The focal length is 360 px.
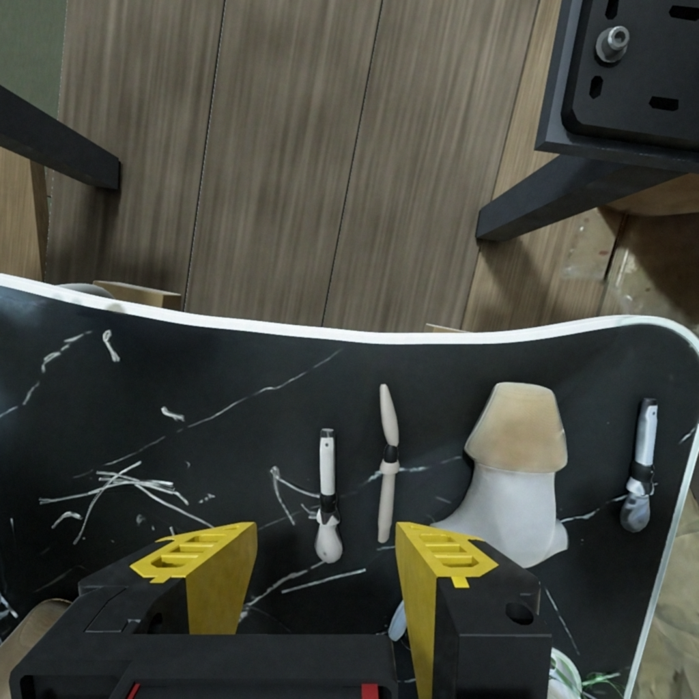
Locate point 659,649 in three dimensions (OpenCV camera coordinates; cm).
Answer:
(27.4, 26.6, 31.9)

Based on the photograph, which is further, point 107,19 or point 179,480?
point 107,19

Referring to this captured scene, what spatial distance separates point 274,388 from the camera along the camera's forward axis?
21.4 cm

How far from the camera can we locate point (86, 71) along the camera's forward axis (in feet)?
1.637

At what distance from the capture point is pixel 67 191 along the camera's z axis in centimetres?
52.0

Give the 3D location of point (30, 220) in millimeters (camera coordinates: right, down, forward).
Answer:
(-522, -211, 589)

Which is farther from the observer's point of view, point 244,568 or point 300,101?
point 300,101

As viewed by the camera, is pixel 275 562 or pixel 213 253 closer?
pixel 275 562

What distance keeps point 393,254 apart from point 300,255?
13.8cm

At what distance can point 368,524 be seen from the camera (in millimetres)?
227

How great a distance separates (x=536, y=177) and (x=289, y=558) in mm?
408

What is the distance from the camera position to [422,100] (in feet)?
1.667

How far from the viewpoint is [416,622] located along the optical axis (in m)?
0.114

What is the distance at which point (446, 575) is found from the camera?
9.2 centimetres

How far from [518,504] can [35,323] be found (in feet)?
0.937

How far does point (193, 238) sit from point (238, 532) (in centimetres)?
50.2

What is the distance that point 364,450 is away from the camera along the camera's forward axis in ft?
0.722
